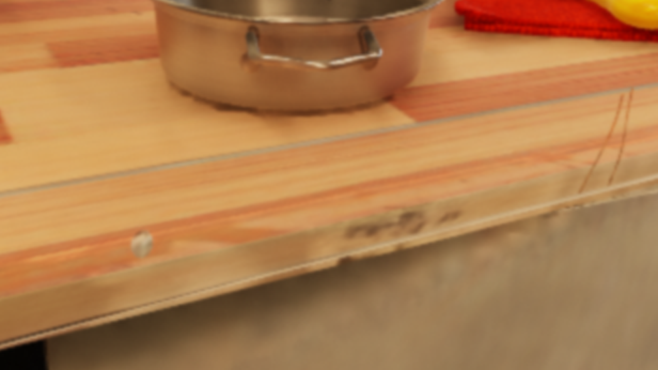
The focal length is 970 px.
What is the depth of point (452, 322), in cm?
26.5
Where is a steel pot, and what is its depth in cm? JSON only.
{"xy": [284, 32], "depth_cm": 27.5}
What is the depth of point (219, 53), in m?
0.282
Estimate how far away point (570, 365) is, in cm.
29.1
